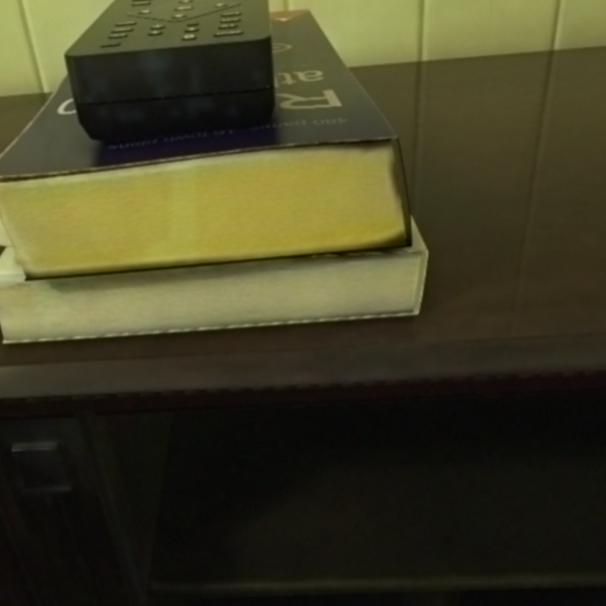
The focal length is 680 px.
### How far are the point at (441, 88) and the remote control at (150, 68) from each other, in cm?
About 23.9 cm

### For this image, determine the depth of the thick book at (282, 170). (in cm)
About 17.4 cm

### How far does the point at (275, 410) lie from the point of view of this shot, in cm?
About 34.6 cm

### The point at (275, 410) to the point at (526, 217), how far, in cm?
About 15.7 cm

### From this vantage point, how far off is the remote control at (150, 68), in cm?
About 16.9 cm

### Estimate the real-world distance between the point at (181, 427) and the thick book at (282, 170). (in cm)
About 19.8 cm

### Identify whichever of the point at (181, 427) and the point at (288, 338) lies farther from the camera.
The point at (181, 427)

### please estimate depth for the point at (441, 88)
(in cm)
About 37.2 cm

